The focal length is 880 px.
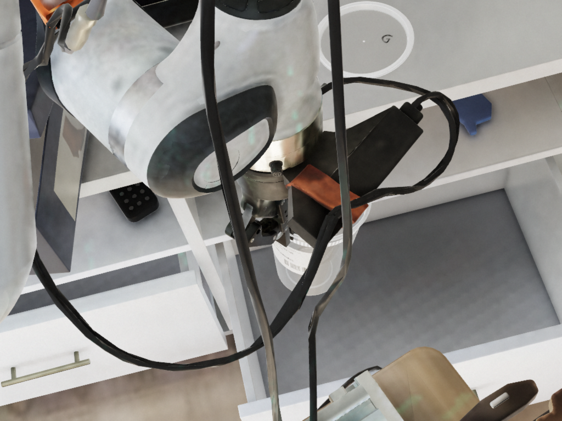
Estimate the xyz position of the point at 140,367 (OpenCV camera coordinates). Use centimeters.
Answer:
(-22.3, 25.0, 140.4)

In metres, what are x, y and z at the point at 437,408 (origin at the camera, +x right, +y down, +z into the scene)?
(0.129, 0.163, 0.727)

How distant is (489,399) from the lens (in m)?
0.665

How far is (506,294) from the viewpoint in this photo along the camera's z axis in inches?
55.00

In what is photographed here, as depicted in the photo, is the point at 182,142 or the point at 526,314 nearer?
the point at 182,142

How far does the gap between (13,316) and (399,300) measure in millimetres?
591

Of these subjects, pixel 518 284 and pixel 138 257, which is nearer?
pixel 138 257

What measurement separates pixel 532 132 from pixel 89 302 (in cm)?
64.6

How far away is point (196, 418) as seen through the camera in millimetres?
1488

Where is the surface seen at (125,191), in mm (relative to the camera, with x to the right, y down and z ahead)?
(-213, -26, 1213)

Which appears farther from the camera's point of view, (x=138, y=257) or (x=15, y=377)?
(x=15, y=377)

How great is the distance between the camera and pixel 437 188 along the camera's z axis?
1443mm

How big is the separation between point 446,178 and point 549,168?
16.2 centimetres

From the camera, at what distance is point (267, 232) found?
85.6 cm

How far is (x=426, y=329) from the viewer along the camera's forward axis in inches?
54.46

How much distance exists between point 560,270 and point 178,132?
86.7cm

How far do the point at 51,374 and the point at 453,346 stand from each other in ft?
2.029

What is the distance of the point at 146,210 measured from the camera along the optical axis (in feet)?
3.931

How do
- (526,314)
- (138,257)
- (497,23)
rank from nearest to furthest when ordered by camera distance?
(497,23)
(138,257)
(526,314)

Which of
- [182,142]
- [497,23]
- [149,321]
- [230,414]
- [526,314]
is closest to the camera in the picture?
[182,142]

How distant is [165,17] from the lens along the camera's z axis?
105.4 centimetres

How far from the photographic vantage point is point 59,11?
57.9 centimetres

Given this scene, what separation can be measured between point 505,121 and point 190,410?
27.99 inches
